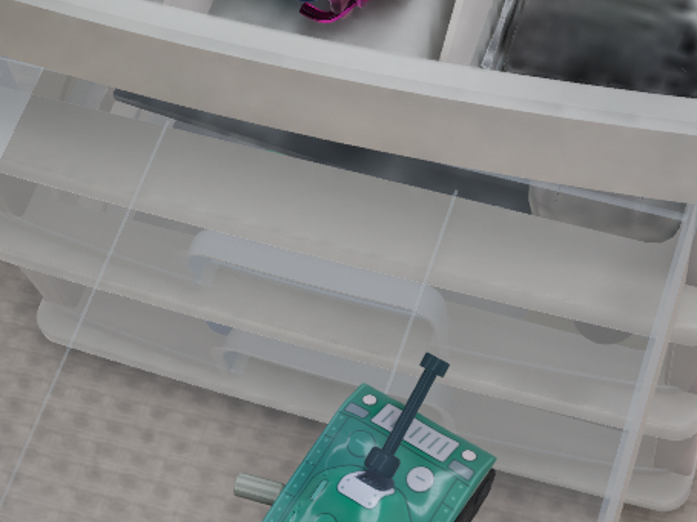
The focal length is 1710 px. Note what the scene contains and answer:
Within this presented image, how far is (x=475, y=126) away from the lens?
13.18 inches

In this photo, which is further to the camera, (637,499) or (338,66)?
(637,499)

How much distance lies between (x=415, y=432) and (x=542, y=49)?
85 millimetres

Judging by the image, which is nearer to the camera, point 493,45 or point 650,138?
point 650,138

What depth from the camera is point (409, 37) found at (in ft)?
1.185

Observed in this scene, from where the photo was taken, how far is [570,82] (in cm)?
33.7

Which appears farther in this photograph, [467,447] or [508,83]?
[467,447]

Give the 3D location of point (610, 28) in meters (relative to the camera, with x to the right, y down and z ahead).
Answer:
(0.052, -0.047, 0.341)

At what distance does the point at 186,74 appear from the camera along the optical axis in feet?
1.154

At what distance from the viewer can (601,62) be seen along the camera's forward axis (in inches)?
13.30

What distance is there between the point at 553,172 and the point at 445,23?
0.043 m

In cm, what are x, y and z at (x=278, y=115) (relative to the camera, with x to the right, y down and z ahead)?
(-1.5, -3.0, 35.5)

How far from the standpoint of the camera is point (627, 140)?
325 millimetres

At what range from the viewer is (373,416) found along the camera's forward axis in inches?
14.26

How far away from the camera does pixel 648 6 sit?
343mm

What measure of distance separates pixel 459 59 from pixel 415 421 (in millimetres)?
78

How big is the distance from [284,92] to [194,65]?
19mm
